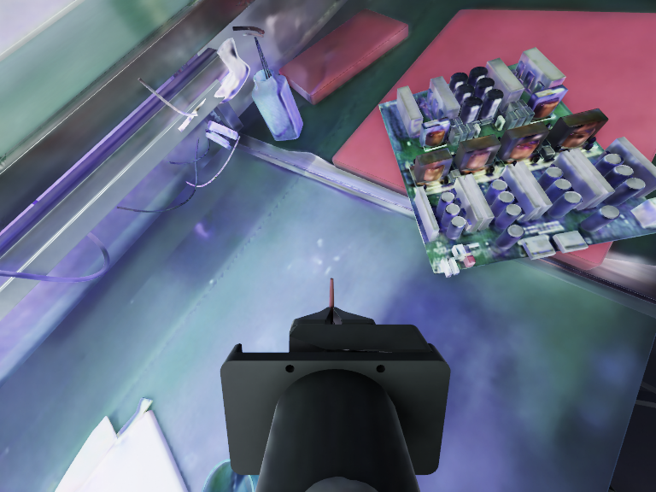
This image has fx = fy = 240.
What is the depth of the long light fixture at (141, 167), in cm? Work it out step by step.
True size: about 26.9 cm
Opposite edges: (57, 263), (239, 57)
Size in pixels = sqrt((239 - 57)^2 + (263 - 57)^2) = 275 px
Depth = focal length * true size / size in pixels = 240 * 26.9 / 275 = 23.5 cm
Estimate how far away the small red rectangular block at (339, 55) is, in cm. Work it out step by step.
True size: about 30.3 cm
Opposite edges: (294, 89), (390, 18)
Size in pixels = sqrt((390 - 294)^2 + (89 - 18)^2) = 119 px
Depth = focal length * true size / size in pixels = 240 * 30.3 / 119 = 61.1 cm
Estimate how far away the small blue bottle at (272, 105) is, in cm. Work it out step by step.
True size: about 7.5 cm
Opposite edges: (259, 111), (293, 98)
Size in pixels = sqrt((293 - 259)^2 + (111 - 98)^2) = 36 px
Depth = focal length * true size / size in pixels = 240 * 7.5 / 36 = 50.0 cm
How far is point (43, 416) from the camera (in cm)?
40.7
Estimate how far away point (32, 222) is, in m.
0.199
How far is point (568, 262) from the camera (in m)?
0.307
